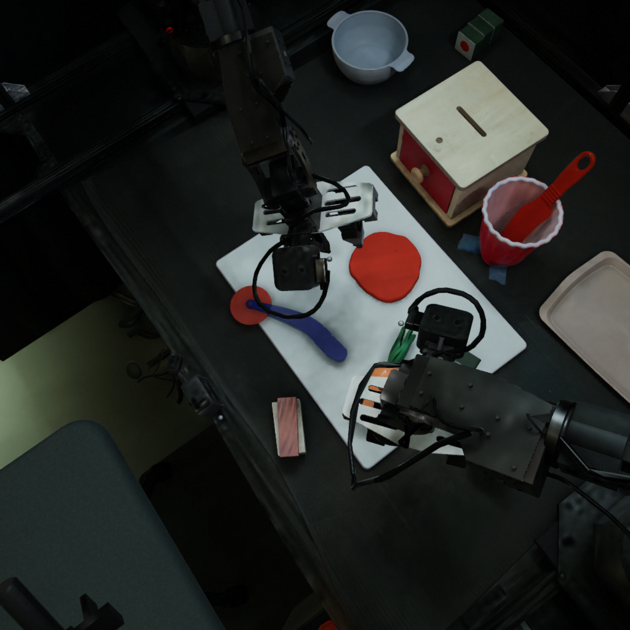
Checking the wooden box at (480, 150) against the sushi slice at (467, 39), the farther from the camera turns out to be the sushi slice.
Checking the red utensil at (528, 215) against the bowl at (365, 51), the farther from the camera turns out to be the bowl.
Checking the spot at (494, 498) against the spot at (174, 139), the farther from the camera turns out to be the spot at (174, 139).
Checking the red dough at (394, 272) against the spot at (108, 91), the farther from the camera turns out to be the spot at (108, 91).
